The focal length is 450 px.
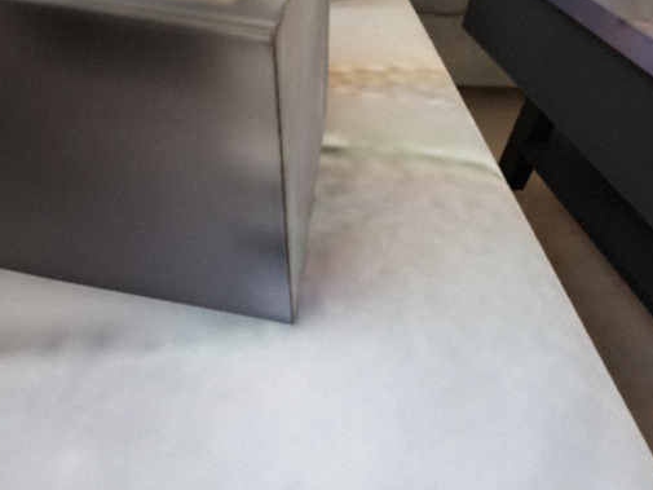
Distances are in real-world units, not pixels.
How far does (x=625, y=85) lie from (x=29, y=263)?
46.6 centimetres

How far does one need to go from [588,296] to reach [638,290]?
0.114 meters

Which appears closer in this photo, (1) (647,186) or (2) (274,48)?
(2) (274,48)

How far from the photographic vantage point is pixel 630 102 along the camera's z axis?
0.385 m

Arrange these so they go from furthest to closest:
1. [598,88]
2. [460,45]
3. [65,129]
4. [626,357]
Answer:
[460,45] > [626,357] > [598,88] > [65,129]

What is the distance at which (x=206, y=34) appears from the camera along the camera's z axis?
10.5 centimetres

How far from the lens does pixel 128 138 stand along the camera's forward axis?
0.445 ft

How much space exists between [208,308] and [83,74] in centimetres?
10.6

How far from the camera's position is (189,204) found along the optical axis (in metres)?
0.151

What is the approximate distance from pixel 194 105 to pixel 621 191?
1.396 ft

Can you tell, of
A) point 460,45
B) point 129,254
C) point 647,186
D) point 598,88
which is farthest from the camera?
point 460,45

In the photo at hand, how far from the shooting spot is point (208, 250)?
0.548ft

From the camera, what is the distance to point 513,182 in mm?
807

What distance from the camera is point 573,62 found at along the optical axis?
1.458 ft

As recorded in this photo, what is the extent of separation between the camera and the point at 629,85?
384mm

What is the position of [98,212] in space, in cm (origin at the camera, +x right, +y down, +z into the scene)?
(-8.1, -1.2, 16.6)

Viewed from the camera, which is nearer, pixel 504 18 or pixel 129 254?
pixel 129 254

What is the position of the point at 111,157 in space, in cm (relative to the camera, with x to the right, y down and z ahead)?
(-6.6, -2.7, 14.3)

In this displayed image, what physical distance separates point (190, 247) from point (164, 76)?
0.069 meters

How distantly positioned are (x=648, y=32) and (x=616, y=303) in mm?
448

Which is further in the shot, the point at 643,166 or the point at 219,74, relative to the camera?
the point at 643,166

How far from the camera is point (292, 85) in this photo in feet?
0.447

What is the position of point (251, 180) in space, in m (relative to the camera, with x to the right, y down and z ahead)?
(-0.022, -0.019, 0.136)
